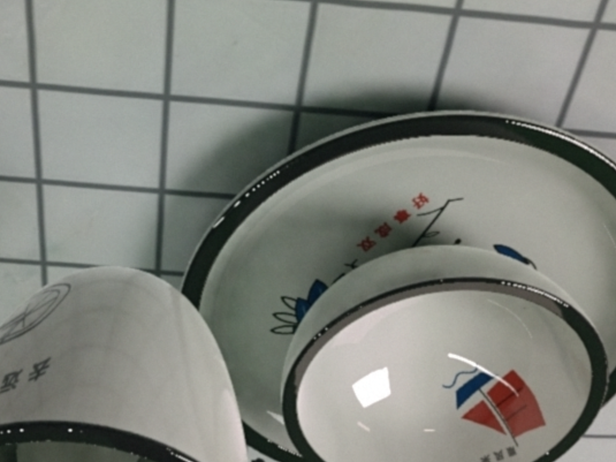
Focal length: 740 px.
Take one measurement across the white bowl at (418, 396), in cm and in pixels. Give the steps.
Real size ~ 11.1 cm
Opposite edges: (282, 373), (609, 373)
Size in the image = 609 - 282 = 327 px
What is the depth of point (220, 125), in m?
0.271
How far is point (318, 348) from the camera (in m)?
0.250
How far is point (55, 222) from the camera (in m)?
0.296
